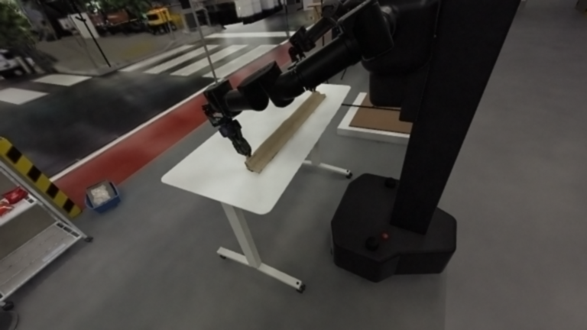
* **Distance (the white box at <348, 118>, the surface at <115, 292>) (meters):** 2.47
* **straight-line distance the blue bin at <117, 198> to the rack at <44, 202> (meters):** 0.54
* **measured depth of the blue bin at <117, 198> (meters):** 2.18
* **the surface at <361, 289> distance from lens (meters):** 1.38
